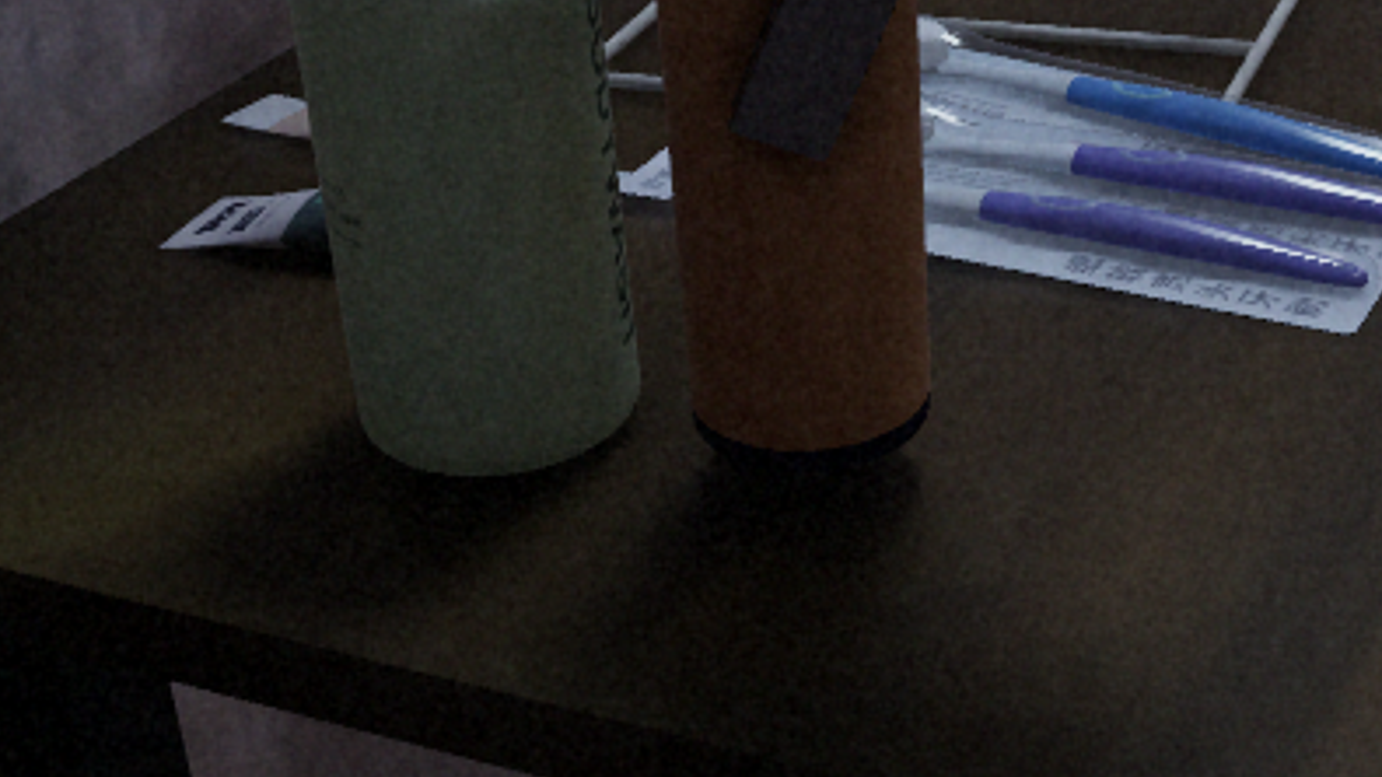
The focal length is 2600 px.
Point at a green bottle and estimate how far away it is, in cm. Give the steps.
Location: (474, 190)
Edge pixels: (326, 212), (619, 180)
Span in the image = √((619 - 326)² + (212 - 180)²) = 295 px
Real span ≈ 6.9 cm
Depth = focal length × real span / span in the image = 2600 × 6.9 / 295 = 60.8 cm
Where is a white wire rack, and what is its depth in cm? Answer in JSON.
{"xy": [1289, 1], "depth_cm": 84.9}
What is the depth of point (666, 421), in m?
0.647
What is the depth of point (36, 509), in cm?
62.8
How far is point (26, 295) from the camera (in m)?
0.728
